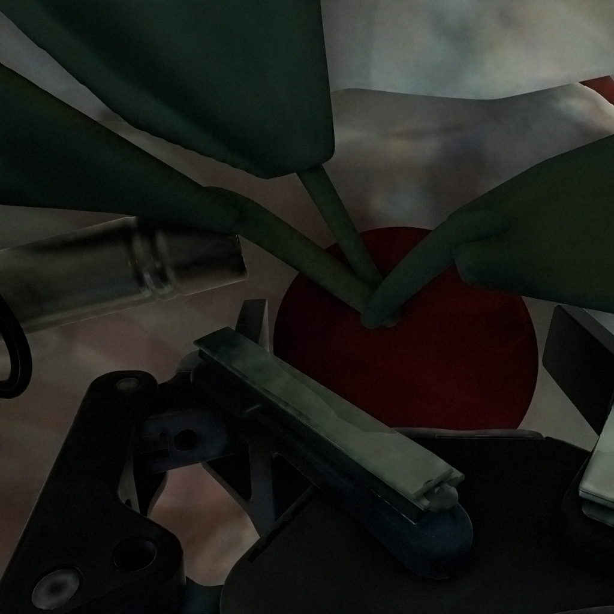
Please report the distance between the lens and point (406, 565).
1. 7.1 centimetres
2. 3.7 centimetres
1
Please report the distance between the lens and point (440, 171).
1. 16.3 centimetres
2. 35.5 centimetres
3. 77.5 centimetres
1
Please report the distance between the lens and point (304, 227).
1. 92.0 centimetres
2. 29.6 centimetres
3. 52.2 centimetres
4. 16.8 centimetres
4
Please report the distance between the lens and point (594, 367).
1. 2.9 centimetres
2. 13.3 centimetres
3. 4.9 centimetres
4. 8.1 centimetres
2
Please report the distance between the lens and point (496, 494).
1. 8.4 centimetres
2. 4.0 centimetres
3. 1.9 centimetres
1
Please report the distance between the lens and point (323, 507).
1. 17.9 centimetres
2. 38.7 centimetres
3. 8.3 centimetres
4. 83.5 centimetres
3
